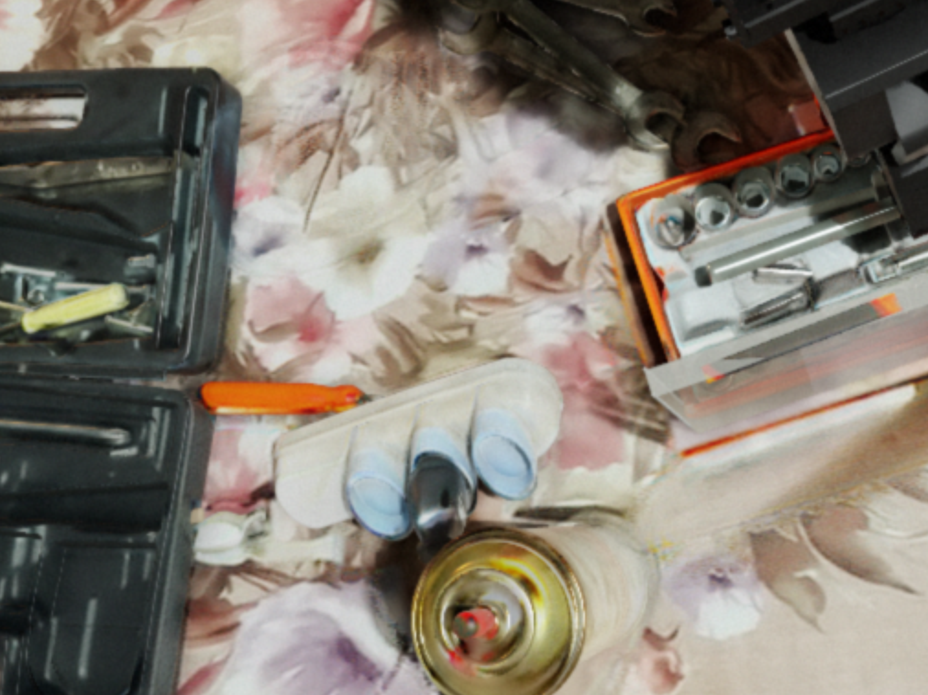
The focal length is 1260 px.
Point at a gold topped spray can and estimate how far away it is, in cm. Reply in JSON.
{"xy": [576, 598], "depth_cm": 41.5}
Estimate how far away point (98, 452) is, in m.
0.605
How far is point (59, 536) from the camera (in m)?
0.598
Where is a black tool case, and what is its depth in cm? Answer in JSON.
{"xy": [74, 518], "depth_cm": 61.1}
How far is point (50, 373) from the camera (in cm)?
61.1
